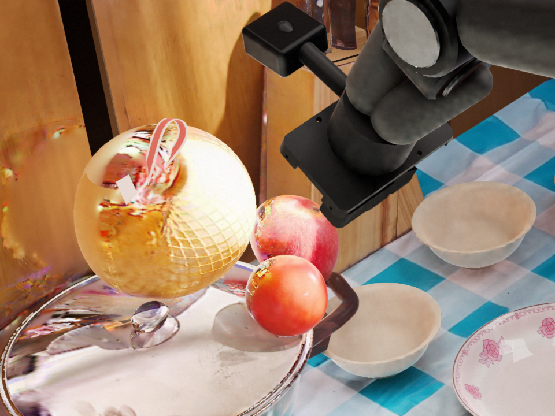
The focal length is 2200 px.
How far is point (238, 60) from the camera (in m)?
1.95
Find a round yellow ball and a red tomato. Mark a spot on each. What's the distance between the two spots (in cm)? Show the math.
Round yellow ball: pixel (163, 195), depth: about 177.8 cm
Red tomato: pixel (303, 300), depth: about 179.2 cm
Difference across the image: about 14.2 cm
Depth difference = 179.2 - 177.8 = 1.4 cm
Distance = sqrt(difference across the image^2 + depth difference^2) = sqrt(14.2^2 + 1.4^2) = 14.3 cm
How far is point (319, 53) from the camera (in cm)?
143.6
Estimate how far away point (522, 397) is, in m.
1.85
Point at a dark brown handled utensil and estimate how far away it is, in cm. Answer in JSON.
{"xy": [341, 8], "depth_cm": 196.5}
